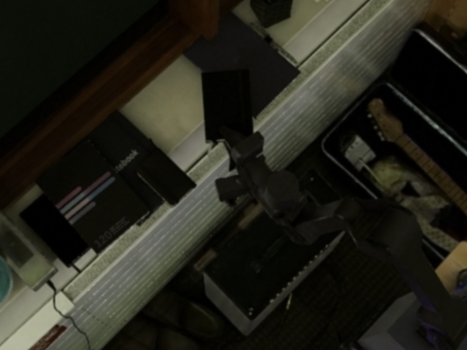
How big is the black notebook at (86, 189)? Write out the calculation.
Real span ≈ 19.6 cm
Endpoints: (61, 159), (124, 233)
Span in the image = sqrt((124 - 61)^2 + (233 - 159)^2) = 97 px
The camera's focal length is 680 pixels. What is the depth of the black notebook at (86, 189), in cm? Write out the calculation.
Depth = focal length * real span / span in the image = 680 * 19.6 / 97 = 137.4 cm
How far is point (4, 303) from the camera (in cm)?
130.3
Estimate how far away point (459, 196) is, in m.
2.399
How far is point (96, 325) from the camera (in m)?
1.843
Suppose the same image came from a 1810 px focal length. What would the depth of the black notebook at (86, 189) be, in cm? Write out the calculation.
Depth = focal length * real span / span in the image = 1810 * 19.6 / 97 = 365.7 cm
